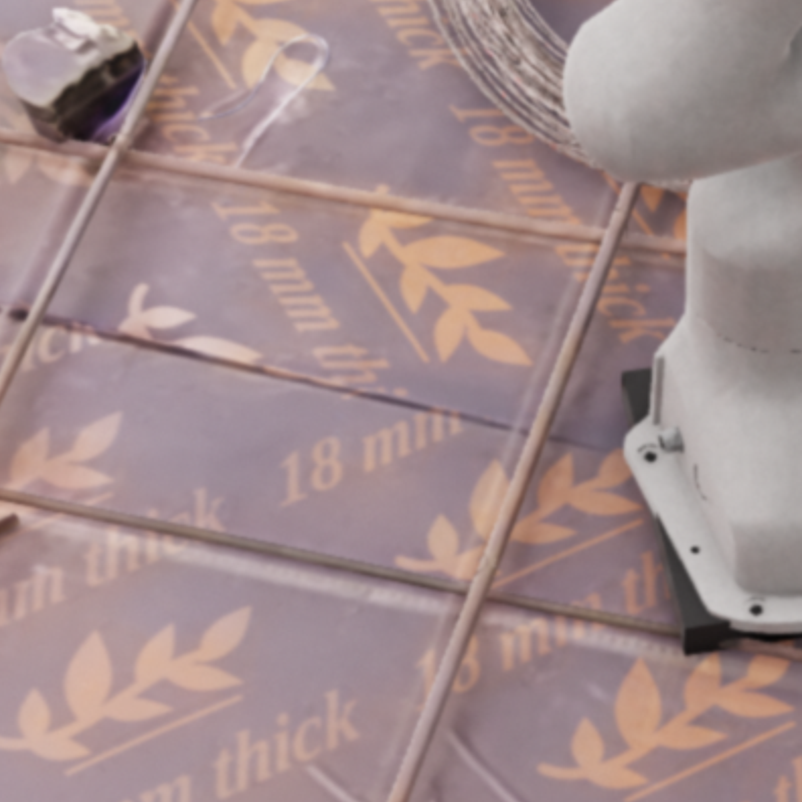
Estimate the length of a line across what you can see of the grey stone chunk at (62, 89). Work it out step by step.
Actual size ≈ 8.7 cm
Opposite edges: (39, 135), (95, 24)
Size in the image = sqrt((95 - 39)^2 + (135 - 24)^2) = 124 px
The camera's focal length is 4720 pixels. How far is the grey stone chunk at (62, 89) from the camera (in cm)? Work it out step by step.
Depth = focal length * actual size / size in the image = 4720 * 8.7 / 124 = 331.2 cm
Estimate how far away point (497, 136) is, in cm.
312.5
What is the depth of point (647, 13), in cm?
260.5
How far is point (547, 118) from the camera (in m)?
3.082
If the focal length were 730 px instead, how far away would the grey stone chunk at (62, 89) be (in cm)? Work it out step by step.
Depth = focal length * actual size / size in the image = 730 * 8.7 / 124 = 51.2 cm
